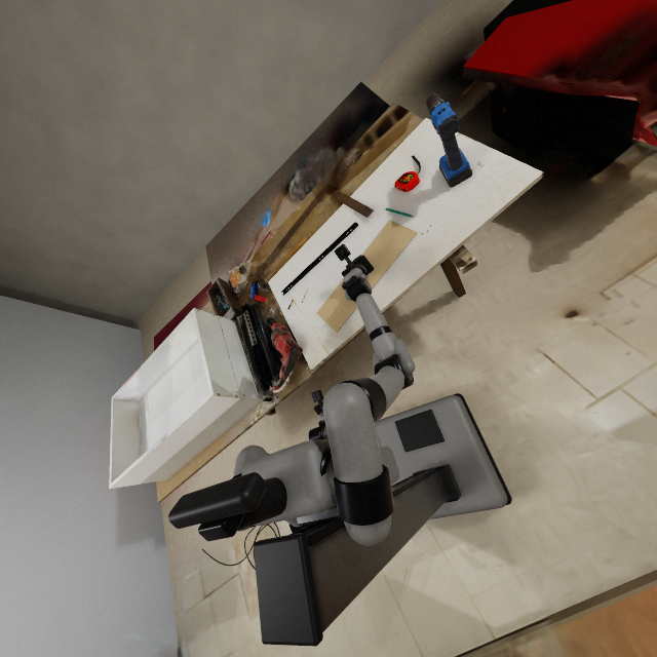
[request] How far does the white drawer at pixel [250, 400] sit from the large white panel at pixel [445, 234] in mm? Tell me briefly.
[reply] Best guess: 956 mm.
[request] Need depth of the black drawer slide at pixel [315, 262] from the camera. Answer in mm. Tell me briefly.
[reply] Close to 1191 mm.
[request] What's the distance from my viewpoint to the large white panel at pixel [445, 234] in mm? Tell me briefly.
[reply] Somewhere near 896 mm.
[request] Say the depth of the white drawer at pixel [250, 400]. Answer in mm. Tell me briefly.
[reply] 1127 mm or so.
[request] Is it the spot at [219, 431] or the spot at [243, 215] that's farther from the camera? Answer in a sentence.
[reply] The more distant is the spot at [243, 215].
[request] If you stretched a string from the spot at [119, 472] straight to the black drawer slide at pixel [315, 262], how long would it be in mm? Answer in a sentence.
[reply] My estimate is 1294 mm.
[request] What's the distance from my viewpoint to the white open box at pixel [150, 416] in mm? Answer in a sentence.
[reply] It's roughly 1393 mm from the lens.
[request] So how far away from us is the spot at [119, 472] in this picture in mm? Tell me briefly.
[reply] Maybe 1234 mm.
